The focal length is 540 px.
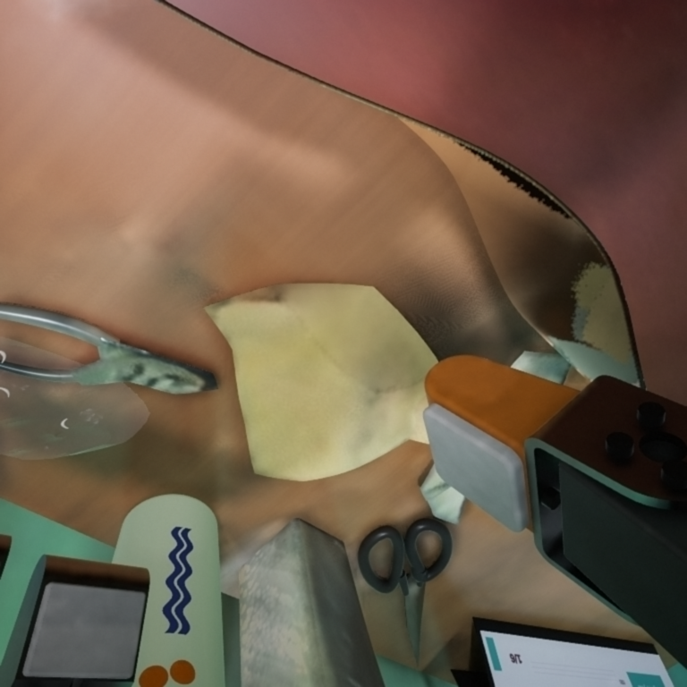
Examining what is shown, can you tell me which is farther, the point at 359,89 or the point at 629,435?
the point at 359,89

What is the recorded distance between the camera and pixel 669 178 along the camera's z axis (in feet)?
0.469

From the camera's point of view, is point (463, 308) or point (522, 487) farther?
point (463, 308)

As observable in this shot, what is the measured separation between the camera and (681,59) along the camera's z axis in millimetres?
127

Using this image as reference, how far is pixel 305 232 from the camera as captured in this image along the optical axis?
27.8 centimetres

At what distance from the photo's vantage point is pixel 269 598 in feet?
1.151

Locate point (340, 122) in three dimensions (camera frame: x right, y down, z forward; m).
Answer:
(-0.001, -0.105, 0.255)

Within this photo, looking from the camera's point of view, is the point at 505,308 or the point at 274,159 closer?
the point at 274,159

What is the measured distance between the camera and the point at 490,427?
0.331ft

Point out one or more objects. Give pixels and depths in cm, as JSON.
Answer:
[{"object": "clear plastic bag", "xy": [40, 413], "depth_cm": 28.8}, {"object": "black scissors", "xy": [417, 594], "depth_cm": 45.1}, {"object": "pliers", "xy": [187, 376], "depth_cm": 29.7}]

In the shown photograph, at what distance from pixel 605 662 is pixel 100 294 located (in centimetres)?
59.1

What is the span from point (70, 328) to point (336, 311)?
0.136 meters

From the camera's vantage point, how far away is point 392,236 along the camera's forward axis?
290 mm

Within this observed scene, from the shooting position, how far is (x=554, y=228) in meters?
0.176

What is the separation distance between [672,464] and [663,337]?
11.3 centimetres

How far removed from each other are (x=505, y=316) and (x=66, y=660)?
279mm

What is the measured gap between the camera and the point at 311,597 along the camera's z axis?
0.330m

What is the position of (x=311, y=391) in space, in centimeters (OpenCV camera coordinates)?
(-1.8, 2.8, 31.2)
